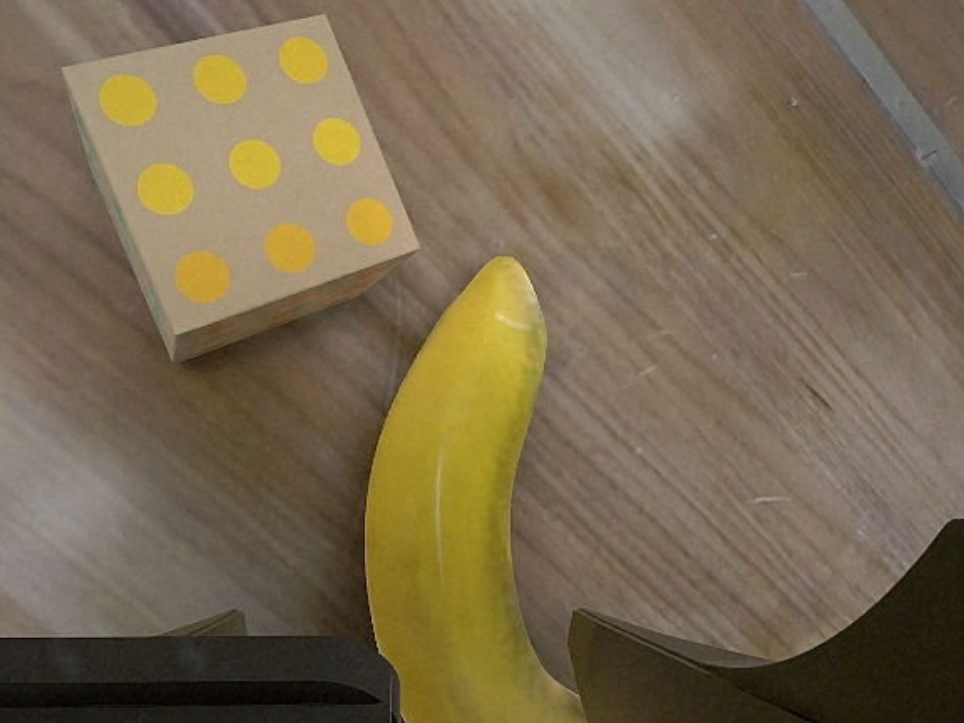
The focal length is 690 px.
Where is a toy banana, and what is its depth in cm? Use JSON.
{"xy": [437, 533], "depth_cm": 17.1}
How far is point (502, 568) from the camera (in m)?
0.179
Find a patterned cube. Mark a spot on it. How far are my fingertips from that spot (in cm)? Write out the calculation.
Where the fingertips would meet: at (409, 625), depth: about 15.7 cm
Patterned cube: at (302, 218), depth: about 14.5 cm
Forward = object depth - fingertip depth = 14.5 - 15.7 = -1.2 cm
Right of the fingertips: about -2.2 cm
Down from the fingertips: about -9.0 cm
Straight-line distance = sqrt(forward^2 + right^2 + down^2) = sqrt((-1.2)^2 + (-2.2)^2 + (-9.0)^2) = 9.3 cm
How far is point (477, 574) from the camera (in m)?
0.175
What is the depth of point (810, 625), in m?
0.255
